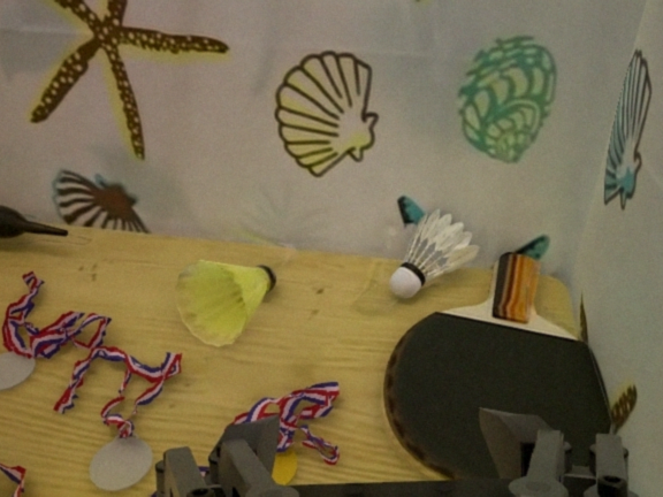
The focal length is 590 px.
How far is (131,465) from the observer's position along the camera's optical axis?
0.389 metres

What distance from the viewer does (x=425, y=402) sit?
416 millimetres

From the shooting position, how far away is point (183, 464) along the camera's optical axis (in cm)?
13.4

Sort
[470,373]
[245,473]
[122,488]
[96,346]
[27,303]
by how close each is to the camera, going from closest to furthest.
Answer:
[245,473] < [122,488] < [470,373] < [96,346] < [27,303]

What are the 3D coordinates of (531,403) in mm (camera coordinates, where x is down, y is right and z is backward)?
(109, 141, -416)

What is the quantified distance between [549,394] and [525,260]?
14.8 cm

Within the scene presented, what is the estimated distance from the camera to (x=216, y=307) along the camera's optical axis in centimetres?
50.5

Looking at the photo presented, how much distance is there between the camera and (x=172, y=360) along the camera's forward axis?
43.9cm

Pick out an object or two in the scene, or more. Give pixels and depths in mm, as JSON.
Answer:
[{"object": "silver medal", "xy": [129, 467], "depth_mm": 387}, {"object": "gold medal", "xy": [289, 421], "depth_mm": 416}, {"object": "white shuttlecock", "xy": [441, 237], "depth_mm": 523}, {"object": "yellow shuttlecock", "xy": [210, 310], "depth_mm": 501}]

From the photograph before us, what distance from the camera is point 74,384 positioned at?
440mm

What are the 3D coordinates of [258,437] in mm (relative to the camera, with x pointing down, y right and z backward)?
(55, -21, -175)

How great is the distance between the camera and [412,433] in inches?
15.58

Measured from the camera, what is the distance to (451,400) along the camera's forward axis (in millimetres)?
416

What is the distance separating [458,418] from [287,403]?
11.9cm

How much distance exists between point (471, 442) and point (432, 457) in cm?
3.0

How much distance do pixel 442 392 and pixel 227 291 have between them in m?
0.203

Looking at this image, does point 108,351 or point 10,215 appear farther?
point 10,215

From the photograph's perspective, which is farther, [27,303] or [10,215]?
[10,215]
